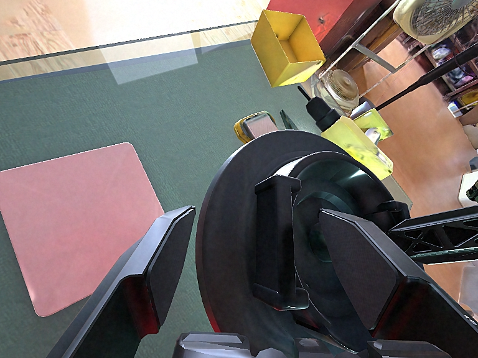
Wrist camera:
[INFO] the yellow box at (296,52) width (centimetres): 13.0
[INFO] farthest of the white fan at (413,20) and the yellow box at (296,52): white fan
